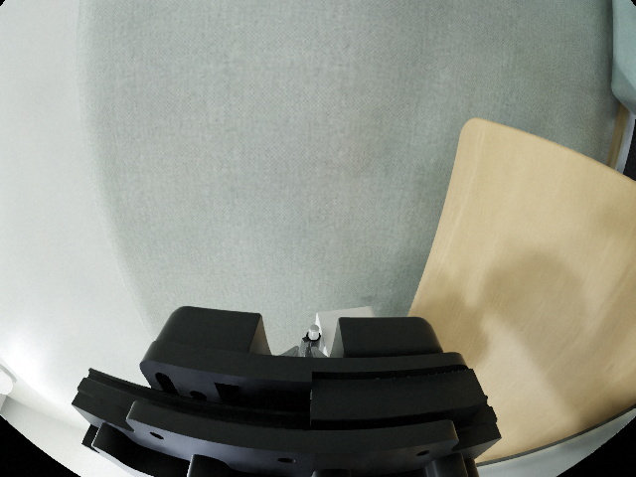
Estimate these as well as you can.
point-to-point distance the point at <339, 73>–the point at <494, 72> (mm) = 166
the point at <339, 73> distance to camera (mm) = 197
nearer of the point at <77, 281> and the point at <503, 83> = point at <503, 83>
